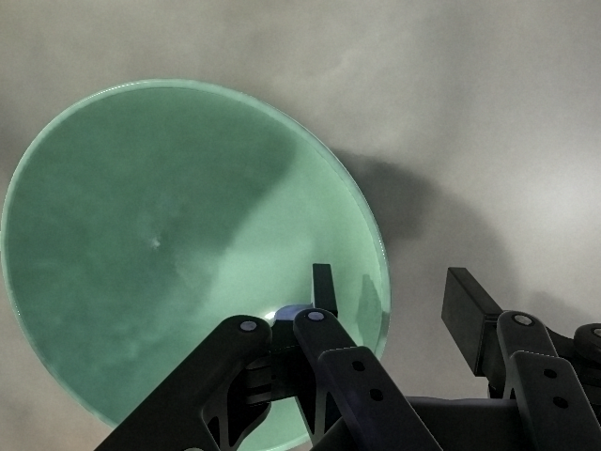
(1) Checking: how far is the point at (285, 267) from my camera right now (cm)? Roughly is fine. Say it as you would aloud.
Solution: Twenty-three centimetres
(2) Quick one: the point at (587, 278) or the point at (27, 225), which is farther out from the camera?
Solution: The point at (587, 278)
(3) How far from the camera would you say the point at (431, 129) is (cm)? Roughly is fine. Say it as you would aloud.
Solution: Twenty centimetres
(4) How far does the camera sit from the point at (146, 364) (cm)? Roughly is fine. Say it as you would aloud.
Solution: Twenty-one centimetres
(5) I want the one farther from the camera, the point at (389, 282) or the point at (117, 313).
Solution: The point at (117, 313)
